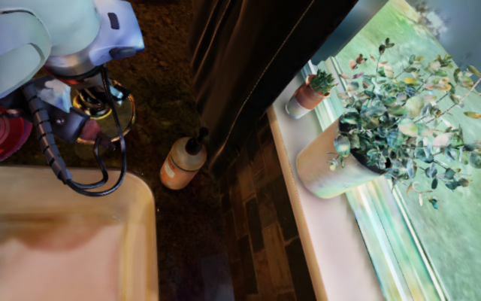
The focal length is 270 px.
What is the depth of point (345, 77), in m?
0.375
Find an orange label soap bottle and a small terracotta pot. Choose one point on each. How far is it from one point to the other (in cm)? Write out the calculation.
Orange label soap bottle: at (181, 167), depth ≈ 50.0 cm
Small terracotta pot: at (300, 104), depth ≈ 42.0 cm
Offset in the image plane ≈ 22.4 cm
Depth offset = 50.0 - 42.0 = 8.0 cm
Distance = √(offset in the image plane² + depth offset²) = √(22.4² + 8.0²) = 23.8 cm
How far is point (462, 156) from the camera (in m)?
0.256
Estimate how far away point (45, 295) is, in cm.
57.9
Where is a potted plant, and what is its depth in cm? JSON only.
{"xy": [333, 163], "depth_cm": 28.9}
